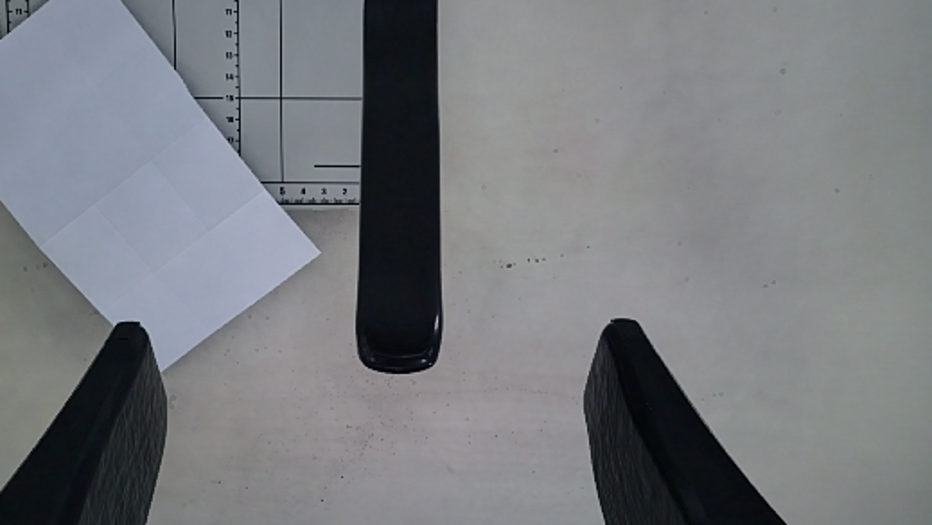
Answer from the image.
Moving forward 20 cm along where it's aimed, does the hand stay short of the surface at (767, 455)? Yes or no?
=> no
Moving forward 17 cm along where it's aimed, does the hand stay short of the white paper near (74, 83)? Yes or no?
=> yes
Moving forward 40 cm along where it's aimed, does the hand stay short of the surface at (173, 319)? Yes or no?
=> no
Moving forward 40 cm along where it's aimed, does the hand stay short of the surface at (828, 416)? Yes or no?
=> no
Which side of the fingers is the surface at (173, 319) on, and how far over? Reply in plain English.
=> It comes to 10.1 cm left.
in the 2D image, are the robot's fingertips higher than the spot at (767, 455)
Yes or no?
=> Yes.
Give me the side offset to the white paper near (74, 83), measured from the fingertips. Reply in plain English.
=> 14.2 cm left, roughly.
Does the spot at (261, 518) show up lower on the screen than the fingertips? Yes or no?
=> Yes.
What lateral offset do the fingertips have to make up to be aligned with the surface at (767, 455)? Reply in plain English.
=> 21.2 cm right, roughly.
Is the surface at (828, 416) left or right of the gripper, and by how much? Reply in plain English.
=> It's 24.3 cm right.
